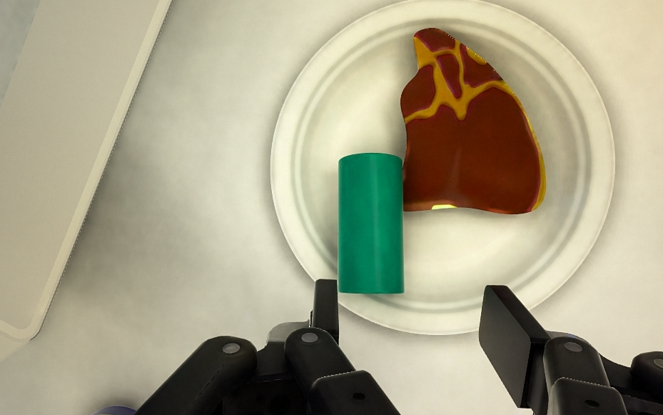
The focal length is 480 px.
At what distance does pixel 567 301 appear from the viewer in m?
0.23

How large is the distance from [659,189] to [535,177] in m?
0.06

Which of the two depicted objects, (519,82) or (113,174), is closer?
(519,82)

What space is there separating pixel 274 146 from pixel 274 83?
38 mm

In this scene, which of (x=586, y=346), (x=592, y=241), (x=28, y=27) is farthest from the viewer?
(x=592, y=241)

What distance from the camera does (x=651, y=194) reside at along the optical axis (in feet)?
0.73

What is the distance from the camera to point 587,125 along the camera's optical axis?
0.21 m

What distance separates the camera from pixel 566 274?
0.21m

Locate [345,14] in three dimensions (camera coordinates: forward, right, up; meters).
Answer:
(0.238, 0.007, 0.095)

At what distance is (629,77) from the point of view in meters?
0.22

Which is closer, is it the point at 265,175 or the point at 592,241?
the point at 592,241

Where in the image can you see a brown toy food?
(477, 128)

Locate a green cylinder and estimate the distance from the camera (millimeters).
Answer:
(358, 248), 201 millimeters

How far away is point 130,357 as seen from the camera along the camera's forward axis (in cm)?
25.8

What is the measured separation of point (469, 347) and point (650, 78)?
14.9 centimetres

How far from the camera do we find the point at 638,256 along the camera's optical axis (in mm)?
223

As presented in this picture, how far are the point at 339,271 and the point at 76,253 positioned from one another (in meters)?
0.15

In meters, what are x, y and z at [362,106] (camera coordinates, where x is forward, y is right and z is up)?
(0.235, 0.015, 0.050)

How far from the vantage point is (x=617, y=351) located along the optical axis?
0.23 m
